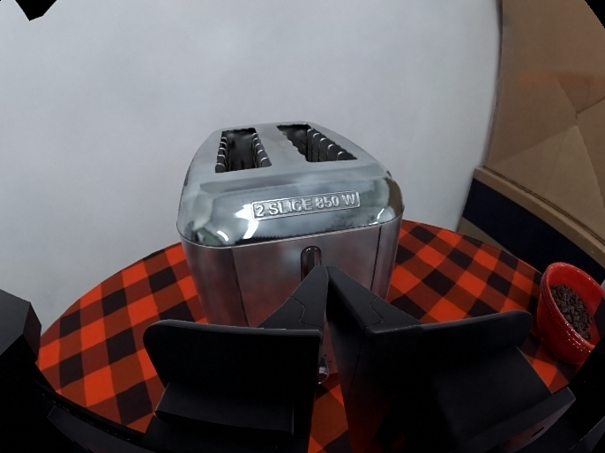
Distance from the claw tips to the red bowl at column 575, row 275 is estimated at 42.7 cm.
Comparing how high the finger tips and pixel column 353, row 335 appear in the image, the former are higher.
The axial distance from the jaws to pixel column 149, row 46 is 27.3 cm.
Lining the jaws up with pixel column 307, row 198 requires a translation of 0.7 cm left and 2.8 cm up.
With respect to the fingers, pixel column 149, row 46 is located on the left.
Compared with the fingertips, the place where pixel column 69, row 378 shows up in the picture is lower.
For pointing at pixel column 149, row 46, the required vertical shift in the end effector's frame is up.
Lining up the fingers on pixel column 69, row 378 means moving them 27.7 cm left and 17.1 cm down.
